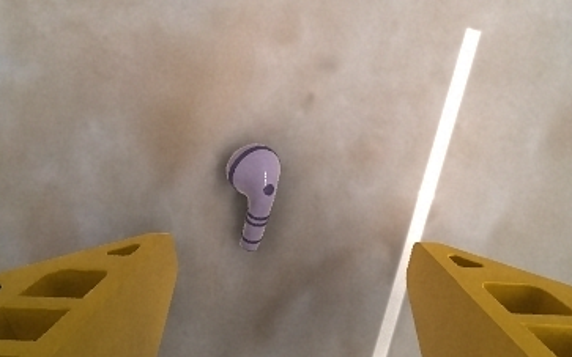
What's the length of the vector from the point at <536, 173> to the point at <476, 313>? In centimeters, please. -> About 8.2 cm.
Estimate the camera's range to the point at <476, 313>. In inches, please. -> About 2.6 in.
